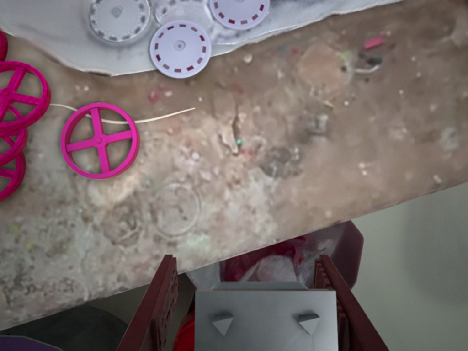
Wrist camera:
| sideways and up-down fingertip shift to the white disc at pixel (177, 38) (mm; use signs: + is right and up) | (-54, 126) |
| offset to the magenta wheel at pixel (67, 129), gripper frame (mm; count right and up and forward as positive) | (-144, 54, 127) |
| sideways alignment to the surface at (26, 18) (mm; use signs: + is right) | -159 |
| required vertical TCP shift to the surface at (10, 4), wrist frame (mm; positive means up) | 144 |
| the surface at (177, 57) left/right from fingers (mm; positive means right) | -53 |
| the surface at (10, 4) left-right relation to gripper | left |
